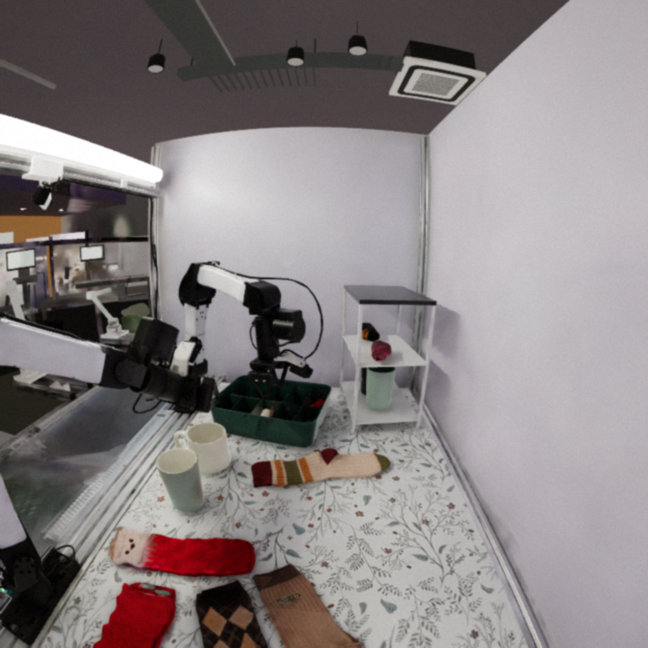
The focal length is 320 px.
[INFO] the brown sock at (x=297, y=598) z-depth: 36 cm.
[INFO] range to the white shelf at (x=408, y=358): 86 cm.
[INFO] the point at (x=620, y=363) distance to camera: 27 cm.
[INFO] real distance the red sock at (x=237, y=551) to the white shelf at (x=408, y=358): 64 cm.
[INFO] camera depth of the point at (x=616, y=310): 28 cm.
